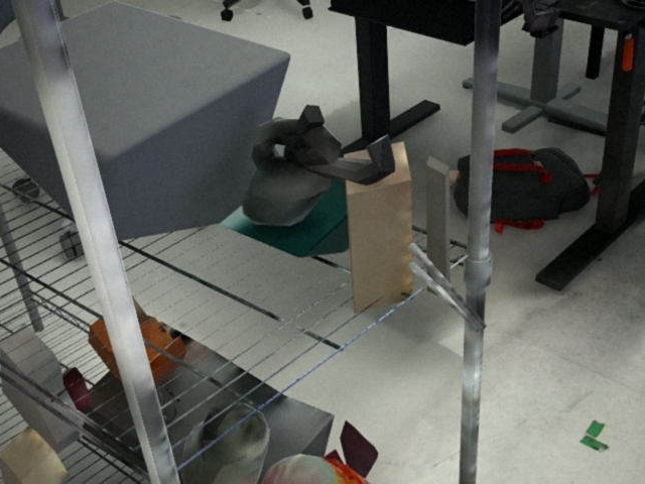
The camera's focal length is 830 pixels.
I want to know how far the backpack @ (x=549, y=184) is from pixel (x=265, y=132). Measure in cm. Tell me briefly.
156 cm or so.
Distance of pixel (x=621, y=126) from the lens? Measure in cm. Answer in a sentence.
It's about 198 cm away.
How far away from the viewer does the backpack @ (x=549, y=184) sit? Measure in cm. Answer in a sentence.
The camera is 232 cm from the backpack @ (x=549, y=184).
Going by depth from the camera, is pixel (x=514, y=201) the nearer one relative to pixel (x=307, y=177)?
No
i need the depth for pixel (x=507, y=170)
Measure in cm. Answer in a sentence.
I'd estimate 236 cm.
